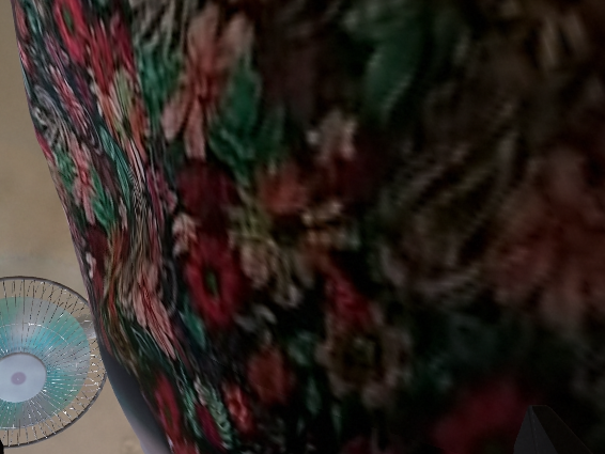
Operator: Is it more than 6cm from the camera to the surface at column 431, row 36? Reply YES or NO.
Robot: YES
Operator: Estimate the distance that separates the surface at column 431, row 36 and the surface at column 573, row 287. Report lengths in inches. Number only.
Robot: 2.3
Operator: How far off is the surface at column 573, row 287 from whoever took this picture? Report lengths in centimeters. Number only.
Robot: 14.3
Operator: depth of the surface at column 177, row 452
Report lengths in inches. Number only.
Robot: 8.3
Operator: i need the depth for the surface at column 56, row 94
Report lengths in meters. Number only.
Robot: 0.254
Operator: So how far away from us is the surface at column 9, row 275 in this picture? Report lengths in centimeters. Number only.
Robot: 162.3
